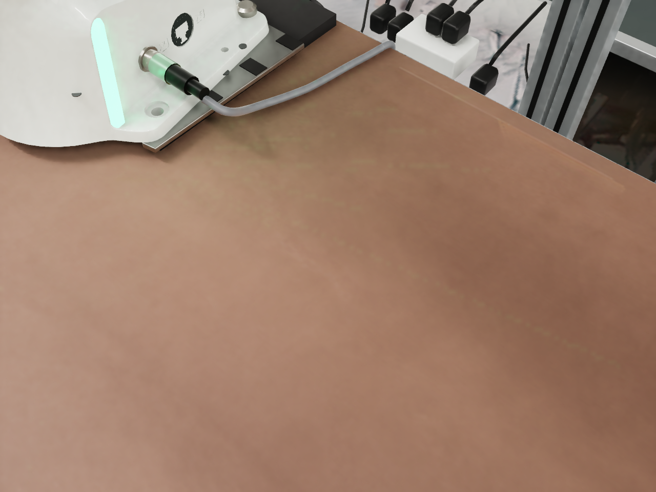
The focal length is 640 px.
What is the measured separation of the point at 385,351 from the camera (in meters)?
0.361

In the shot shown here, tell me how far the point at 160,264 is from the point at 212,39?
191mm

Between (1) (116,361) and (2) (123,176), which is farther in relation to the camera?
(2) (123,176)

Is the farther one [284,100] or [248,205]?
[284,100]

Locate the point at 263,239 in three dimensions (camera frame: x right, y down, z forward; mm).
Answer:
(-41, -4, 408)

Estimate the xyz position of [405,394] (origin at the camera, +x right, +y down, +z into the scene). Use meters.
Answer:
(0.042, 0.080, 0.346)

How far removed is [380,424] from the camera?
13.24 inches

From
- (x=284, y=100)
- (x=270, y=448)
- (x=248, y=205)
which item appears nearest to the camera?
(x=270, y=448)

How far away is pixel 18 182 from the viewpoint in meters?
0.437

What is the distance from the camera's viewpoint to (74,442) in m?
0.331

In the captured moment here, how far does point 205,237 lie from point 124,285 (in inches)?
2.27

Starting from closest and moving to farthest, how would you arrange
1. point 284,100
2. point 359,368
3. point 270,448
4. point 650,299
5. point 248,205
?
1. point 270,448
2. point 359,368
3. point 650,299
4. point 248,205
5. point 284,100

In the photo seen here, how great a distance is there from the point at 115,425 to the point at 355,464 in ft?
0.417

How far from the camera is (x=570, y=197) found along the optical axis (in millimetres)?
427

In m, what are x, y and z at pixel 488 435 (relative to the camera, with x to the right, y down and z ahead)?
(0.083, 0.098, 0.332)

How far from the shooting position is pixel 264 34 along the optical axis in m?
0.505

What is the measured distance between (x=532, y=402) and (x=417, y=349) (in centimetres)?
6.6

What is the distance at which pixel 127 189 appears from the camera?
43.2 centimetres

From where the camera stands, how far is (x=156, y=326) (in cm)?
37.1

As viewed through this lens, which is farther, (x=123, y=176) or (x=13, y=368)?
(x=123, y=176)

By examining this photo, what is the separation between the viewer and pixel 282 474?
12.64 inches

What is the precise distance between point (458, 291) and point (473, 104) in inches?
6.60

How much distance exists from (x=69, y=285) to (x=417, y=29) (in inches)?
35.02
